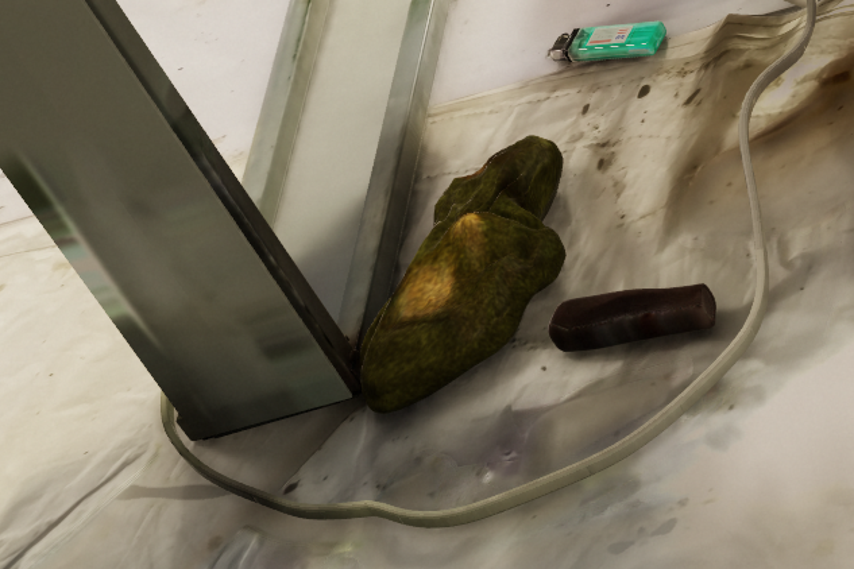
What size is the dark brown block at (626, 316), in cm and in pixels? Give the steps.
Real size ≈ 10.2 cm
Opposite edges: (547, 330), (714, 301)
Size in the image = √((714 - 547)² + (330 - 301)²) = 169 px
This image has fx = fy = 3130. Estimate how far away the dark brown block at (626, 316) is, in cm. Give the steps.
Distance = focal length × real size / size in the image = 3130 × 10.2 / 169 = 188.9 cm
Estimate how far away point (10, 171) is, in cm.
181.2
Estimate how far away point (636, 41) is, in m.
2.011
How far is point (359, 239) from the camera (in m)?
1.989
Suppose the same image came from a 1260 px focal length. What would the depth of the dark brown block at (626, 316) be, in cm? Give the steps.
Distance = focal length × real size / size in the image = 1260 × 10.2 / 169 = 76.0 cm
